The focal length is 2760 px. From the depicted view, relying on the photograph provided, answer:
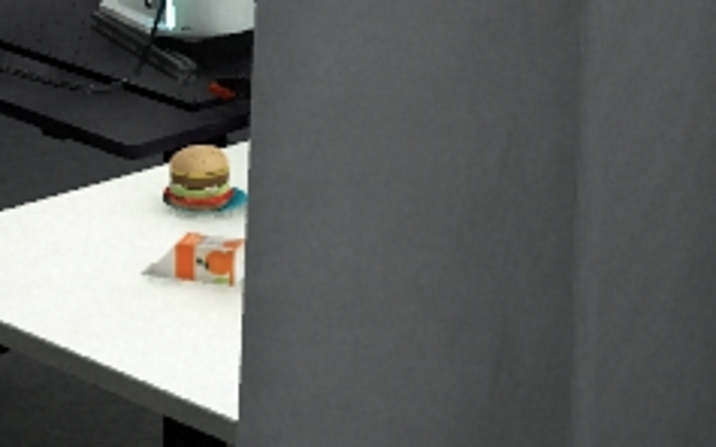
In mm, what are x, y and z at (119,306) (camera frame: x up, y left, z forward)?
(-87, 250, 2886)

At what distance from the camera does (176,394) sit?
2666 mm

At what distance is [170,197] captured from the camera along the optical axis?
10.388 feet

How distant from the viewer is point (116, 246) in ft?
10.047

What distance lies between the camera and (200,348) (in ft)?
9.113

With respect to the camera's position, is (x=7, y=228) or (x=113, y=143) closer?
(x=7, y=228)

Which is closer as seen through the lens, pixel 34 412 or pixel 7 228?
pixel 7 228

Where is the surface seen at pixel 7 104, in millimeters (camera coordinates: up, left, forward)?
(152, 447, 3501)

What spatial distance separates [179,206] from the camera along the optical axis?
316.9 cm

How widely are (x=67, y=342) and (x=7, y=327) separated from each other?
86mm

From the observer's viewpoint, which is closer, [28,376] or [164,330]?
[164,330]

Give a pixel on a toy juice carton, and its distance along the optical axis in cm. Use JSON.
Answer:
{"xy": [219, 264], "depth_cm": 294.3}

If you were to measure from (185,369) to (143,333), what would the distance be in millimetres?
107

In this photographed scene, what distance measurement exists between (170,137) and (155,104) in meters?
0.125

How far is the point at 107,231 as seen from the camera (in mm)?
3109

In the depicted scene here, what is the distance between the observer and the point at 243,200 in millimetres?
3189

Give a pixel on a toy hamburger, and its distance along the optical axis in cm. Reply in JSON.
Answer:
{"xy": [194, 173], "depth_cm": 314.6}

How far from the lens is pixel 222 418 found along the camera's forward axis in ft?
8.609

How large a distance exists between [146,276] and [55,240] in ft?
0.516
